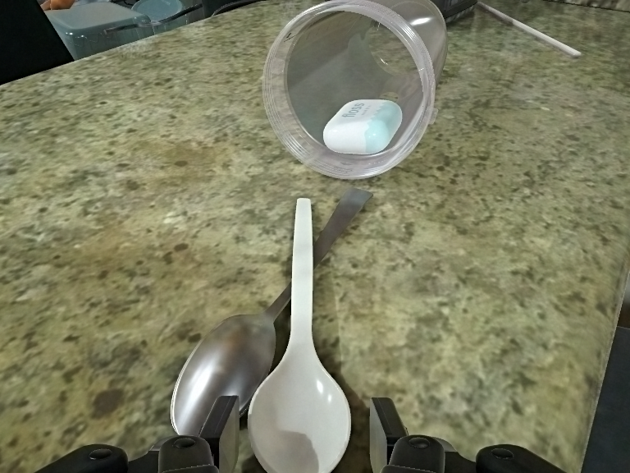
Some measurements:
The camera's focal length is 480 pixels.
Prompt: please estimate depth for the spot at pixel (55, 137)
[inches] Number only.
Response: 13.8

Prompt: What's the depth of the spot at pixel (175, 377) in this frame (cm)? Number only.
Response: 19.4

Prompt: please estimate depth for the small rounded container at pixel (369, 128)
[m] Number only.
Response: 0.300

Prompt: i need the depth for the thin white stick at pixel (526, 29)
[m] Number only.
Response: 0.555

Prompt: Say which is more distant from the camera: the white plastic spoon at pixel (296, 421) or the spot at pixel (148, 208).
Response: spot at pixel (148, 208)

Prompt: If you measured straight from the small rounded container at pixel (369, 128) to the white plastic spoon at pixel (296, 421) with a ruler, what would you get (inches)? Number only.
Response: 7.4

